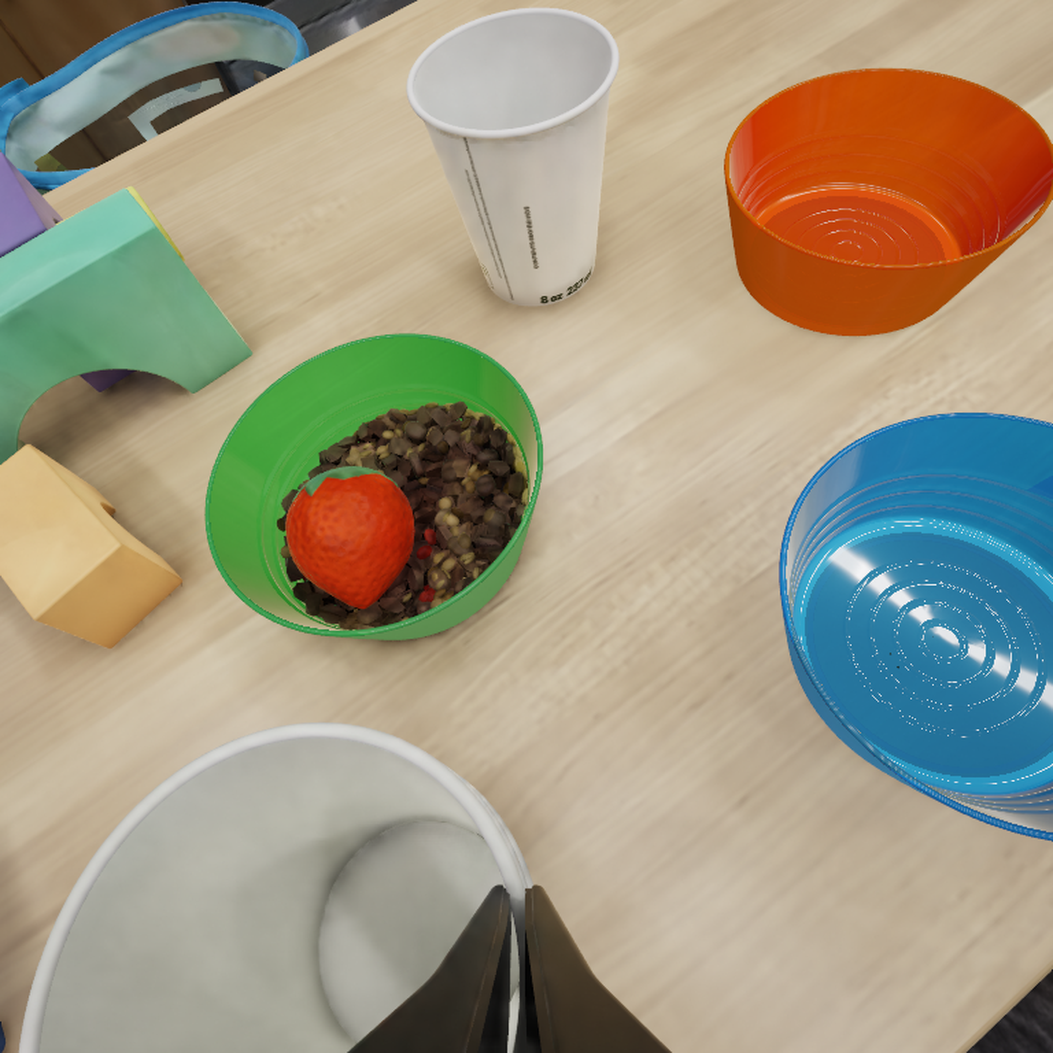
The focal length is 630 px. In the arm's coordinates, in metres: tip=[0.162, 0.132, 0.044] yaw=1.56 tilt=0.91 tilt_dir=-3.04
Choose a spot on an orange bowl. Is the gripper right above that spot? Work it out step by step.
Orange bowl: at (880, 159)
Going straight down, the gripper lands at: (521, 902)
Error right in the image ≈ 0.156 m
Error up in the image ≈ 0.294 m
Image right, in the arm's axes = (cos(yaw), sin(yaw)) = (cos(1.56), sin(1.56)) = (0.011, 1.000)
Image up, in the arm's axes = (-sin(yaw), cos(yaw)) = (-1.000, 0.011)
Move = error right · image right + error up · image up = 0.156 · (0.011, 1.000) + 0.294 · (-1.000, 0.011) = (-0.292, 0.159) m
Target = tip + move = (0.162, 0.132) + (-0.292, 0.159) = (-0.130, 0.291) m
Distance to move = √((-0.292)² + 0.159²) = 0.332 m
Lined up (within 0.02 m)? 0.332 ≥ 0.02, so no
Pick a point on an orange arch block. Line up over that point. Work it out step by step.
Orange arch block: at (63, 547)
Going straight down, the gripper lands at: (521, 902)
Error right in the image ≈ -0.181 m
Error up in the image ≈ 0.106 m
Image right, in the arm's axes = (cos(yaw), sin(yaw)) = (cos(1.56), sin(1.56)) = (0.011, 1.000)
Image up, in the arm's axes = (-sin(yaw), cos(yaw)) = (-1.000, 0.011)
Move = error right · image right + error up · image up = -0.181 · (0.011, 1.000) + 0.106 · (-1.000, 0.011) = (-0.108, -0.180) m
Target = tip + move = (0.162, 0.132) + (-0.108, -0.180) = (0.054, -0.048) m
Distance to move = √((-0.108)² + (-0.180)²) = 0.210 m
Lined up before the move (within 0.02 m)? 0.210 ≥ 0.02, so no
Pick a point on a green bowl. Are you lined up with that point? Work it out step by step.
Green bowl: at (251, 499)
Going straight down, the gripper lands at: (521, 902)
Error right in the image ≈ -0.114 m
Error up in the image ≈ 0.126 m
Image right, in the arm's axes = (cos(yaw), sin(yaw)) = (cos(1.56), sin(1.56)) = (0.011, 1.000)
Image up, in the arm's axes = (-sin(yaw), cos(yaw)) = (-1.000, 0.011)
Move = error right · image right + error up · image up = -0.114 · (0.011, 1.000) + 0.126 · (-1.000, 0.011) = (-0.127, -0.113) m
Target = tip + move = (0.162, 0.132) + (-0.127, -0.113) = (0.035, 0.019) m
Distance to move = √((-0.127)² + (-0.113)²) = 0.170 m
Lined up (within 0.02 m)? 0.170 ≥ 0.02, so no
